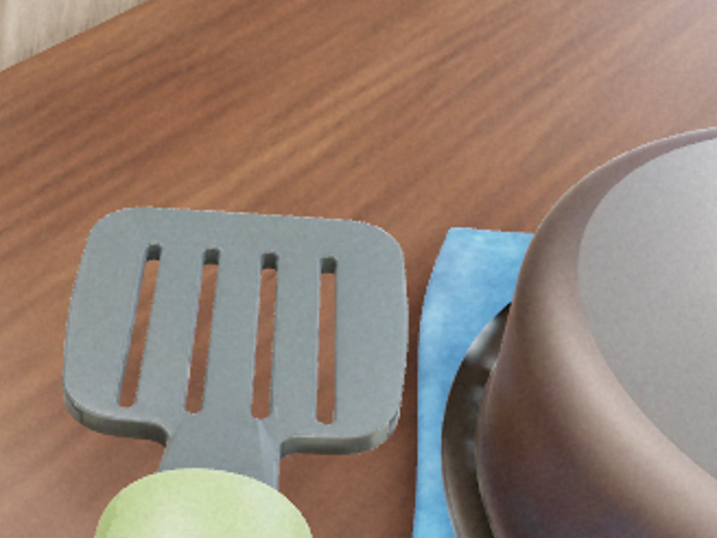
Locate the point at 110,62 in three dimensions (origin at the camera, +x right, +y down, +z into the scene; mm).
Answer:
(-47, -39, 260)

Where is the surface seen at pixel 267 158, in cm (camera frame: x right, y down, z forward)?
(-1.6, -1.9, 24.2)

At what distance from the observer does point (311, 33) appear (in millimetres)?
275

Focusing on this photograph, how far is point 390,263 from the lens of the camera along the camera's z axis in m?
0.151

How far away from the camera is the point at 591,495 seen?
5.96 inches

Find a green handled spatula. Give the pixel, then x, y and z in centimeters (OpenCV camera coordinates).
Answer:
[206,532], at (-1.1, 2.0, 10.6)

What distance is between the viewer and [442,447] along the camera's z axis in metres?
0.183

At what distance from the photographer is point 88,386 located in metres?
0.133

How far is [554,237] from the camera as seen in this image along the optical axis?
0.567ft

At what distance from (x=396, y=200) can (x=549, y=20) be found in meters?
0.072

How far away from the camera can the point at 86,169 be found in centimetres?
23.4

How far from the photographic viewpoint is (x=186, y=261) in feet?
0.487

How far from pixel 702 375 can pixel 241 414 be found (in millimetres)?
53
